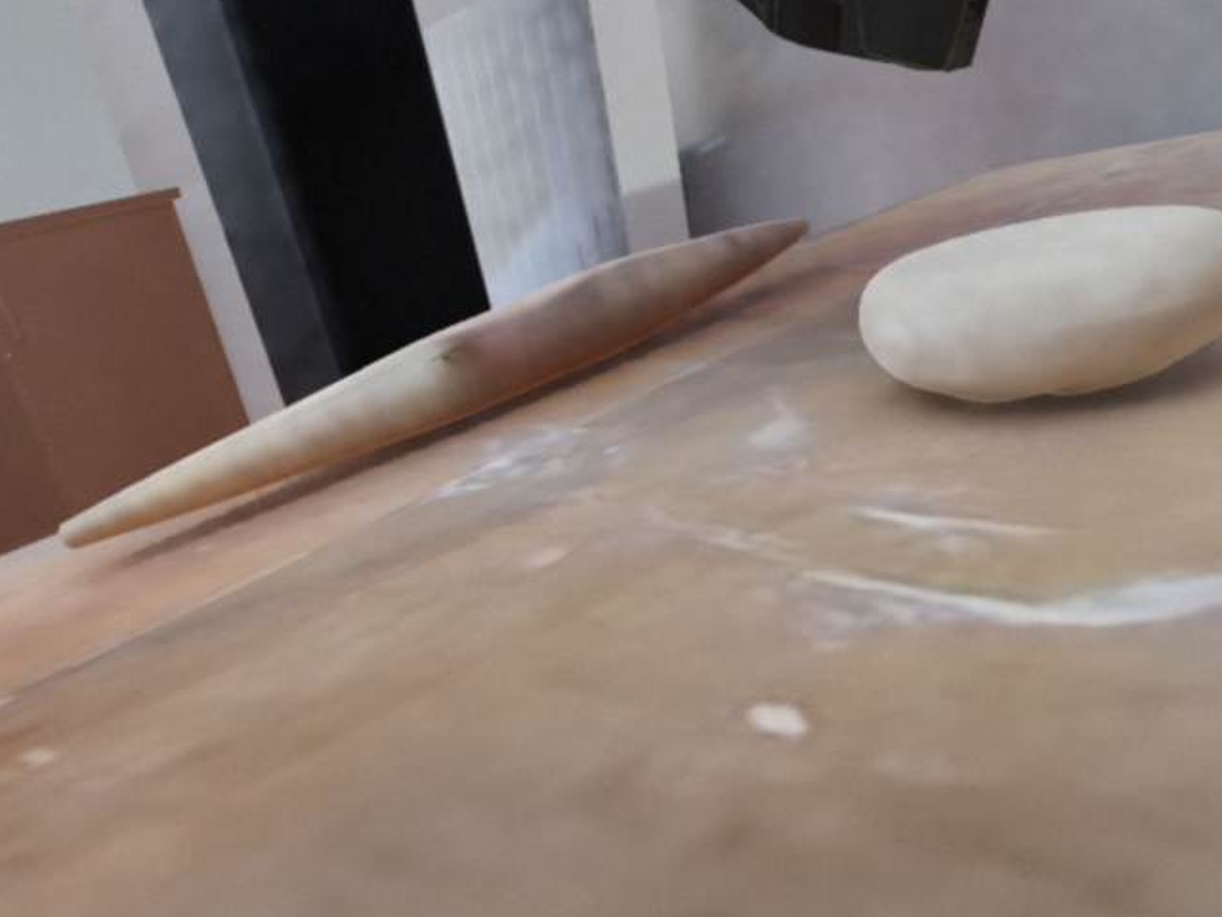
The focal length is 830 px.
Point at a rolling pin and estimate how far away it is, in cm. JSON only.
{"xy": [600, 327], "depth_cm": 29.2}
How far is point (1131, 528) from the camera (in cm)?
12.7
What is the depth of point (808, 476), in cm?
17.3
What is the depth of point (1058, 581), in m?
0.119
